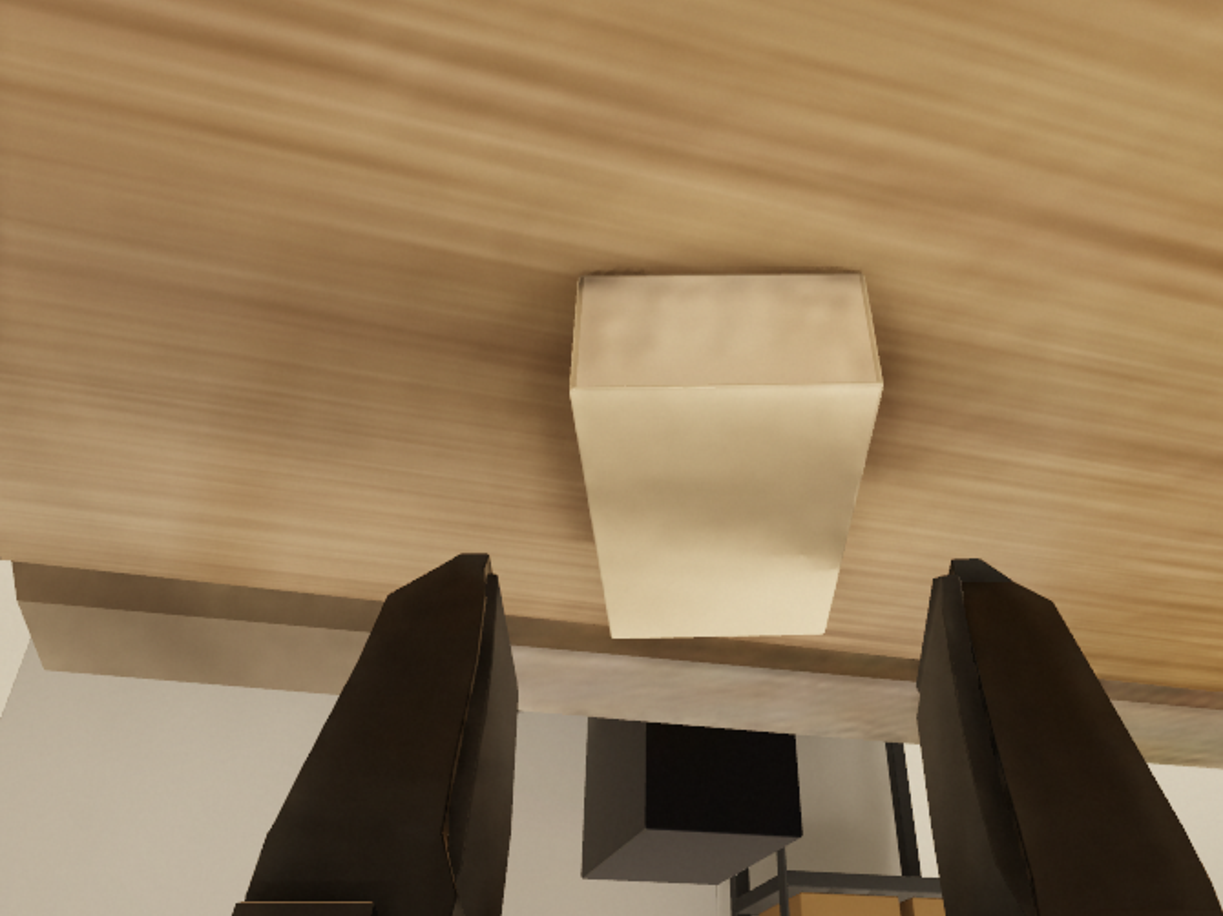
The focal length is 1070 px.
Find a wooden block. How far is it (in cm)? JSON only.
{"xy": [687, 515], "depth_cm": 12.1}
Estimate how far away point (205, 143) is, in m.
0.095
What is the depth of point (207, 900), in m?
1.439
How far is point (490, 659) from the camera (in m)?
0.103
